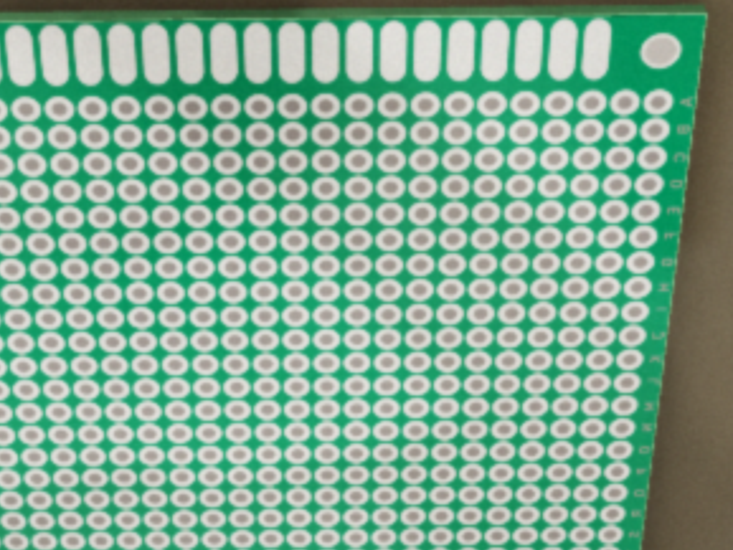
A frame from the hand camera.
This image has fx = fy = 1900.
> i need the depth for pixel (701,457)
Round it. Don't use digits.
Seven inches
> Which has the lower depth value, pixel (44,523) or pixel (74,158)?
Pixel (74,158)
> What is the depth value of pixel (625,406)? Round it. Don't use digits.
Six inches
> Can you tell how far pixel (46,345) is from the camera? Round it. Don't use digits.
Six inches
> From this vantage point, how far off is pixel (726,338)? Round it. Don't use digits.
Six inches
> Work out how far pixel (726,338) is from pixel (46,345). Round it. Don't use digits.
Two inches
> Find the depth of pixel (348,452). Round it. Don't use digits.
Seven inches
